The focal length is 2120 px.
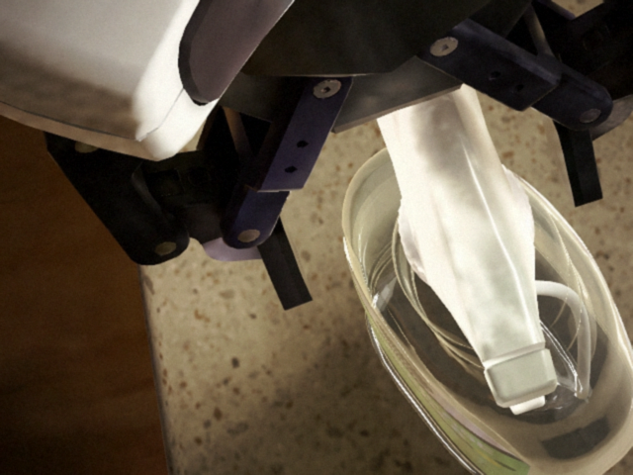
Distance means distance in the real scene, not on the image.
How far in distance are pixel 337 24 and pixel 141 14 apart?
0.240 ft

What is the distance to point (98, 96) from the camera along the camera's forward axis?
1.035 ft

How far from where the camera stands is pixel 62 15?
31.8 centimetres

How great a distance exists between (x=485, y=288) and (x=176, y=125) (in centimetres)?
16.1

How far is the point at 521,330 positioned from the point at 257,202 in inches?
2.54

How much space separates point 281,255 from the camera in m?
0.493

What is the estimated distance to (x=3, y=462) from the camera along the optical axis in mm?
1648

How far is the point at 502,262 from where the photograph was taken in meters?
0.471

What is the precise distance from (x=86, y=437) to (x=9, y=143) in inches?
9.70

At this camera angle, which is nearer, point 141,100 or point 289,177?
point 141,100

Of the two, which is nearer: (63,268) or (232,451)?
(232,451)

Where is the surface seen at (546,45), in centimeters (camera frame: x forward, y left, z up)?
(45.9, -5.0, 4.2)

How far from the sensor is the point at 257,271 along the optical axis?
761 mm

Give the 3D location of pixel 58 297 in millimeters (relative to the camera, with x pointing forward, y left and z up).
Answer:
(1669, 203, -47)

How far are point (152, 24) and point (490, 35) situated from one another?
0.137 m

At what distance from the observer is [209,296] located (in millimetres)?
761

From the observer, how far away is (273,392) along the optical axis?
0.752m

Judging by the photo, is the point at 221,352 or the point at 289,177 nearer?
the point at 289,177

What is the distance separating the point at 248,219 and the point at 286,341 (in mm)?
287

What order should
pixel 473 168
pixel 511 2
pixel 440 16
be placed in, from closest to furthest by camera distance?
pixel 440 16 < pixel 511 2 < pixel 473 168

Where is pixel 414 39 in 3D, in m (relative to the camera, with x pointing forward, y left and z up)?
(0.393, -0.018, 0.037)

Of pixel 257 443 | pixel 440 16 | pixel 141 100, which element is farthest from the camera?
pixel 257 443

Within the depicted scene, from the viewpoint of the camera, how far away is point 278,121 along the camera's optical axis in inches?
17.34
